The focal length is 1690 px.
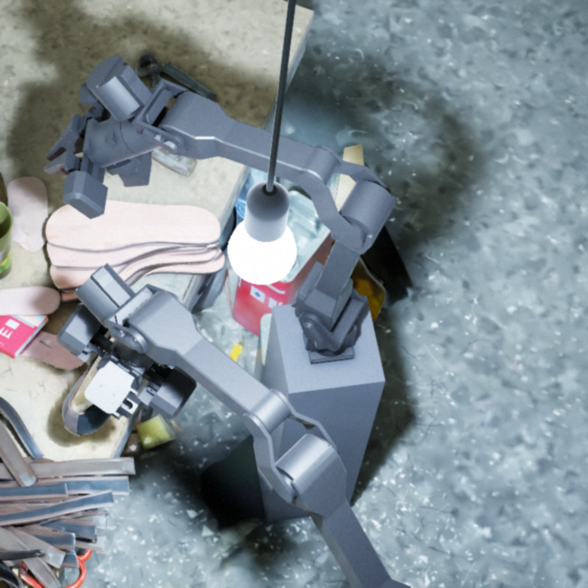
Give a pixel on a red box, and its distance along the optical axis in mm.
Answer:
(26, 328), 2393 mm

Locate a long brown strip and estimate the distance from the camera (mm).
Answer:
(122, 467), 2328 mm

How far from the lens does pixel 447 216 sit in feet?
10.520

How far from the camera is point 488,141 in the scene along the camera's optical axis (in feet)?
10.831

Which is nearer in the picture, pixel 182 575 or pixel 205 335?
pixel 182 575

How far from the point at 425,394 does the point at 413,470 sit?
0.492 ft

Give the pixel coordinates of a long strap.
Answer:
(70,507)

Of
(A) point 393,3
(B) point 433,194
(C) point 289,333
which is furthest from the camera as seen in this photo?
(A) point 393,3

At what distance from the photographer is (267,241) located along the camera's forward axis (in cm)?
141.6

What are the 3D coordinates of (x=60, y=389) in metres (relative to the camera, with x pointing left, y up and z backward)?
(0.326, -0.133, -2.371)

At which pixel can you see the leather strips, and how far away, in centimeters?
(41, 541), 222.6 centimeters

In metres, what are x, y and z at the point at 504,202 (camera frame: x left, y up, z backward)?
(-0.403, 0.175, -3.236)

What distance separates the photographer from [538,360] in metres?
3.077

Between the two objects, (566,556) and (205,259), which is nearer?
(205,259)

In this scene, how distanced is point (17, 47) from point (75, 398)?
69.7 cm

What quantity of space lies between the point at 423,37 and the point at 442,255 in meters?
0.509

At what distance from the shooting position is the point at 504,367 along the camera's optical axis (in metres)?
3.061

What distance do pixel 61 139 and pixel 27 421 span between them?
397mm

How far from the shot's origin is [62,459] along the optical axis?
91.41 inches

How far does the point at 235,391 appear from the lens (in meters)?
1.978

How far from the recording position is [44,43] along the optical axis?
8.682ft
